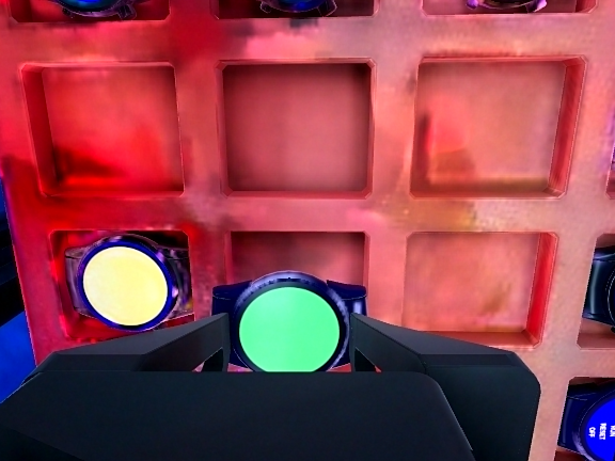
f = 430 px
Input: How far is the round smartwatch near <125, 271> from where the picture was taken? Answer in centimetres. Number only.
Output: 16.9
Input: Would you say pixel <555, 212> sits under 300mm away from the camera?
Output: Yes
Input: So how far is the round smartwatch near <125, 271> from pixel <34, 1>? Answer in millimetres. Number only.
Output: 105
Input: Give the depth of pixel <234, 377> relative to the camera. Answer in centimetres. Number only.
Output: 6.9
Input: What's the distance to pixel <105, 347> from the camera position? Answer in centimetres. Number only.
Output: 8.1
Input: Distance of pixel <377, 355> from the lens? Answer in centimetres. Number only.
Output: 10.6
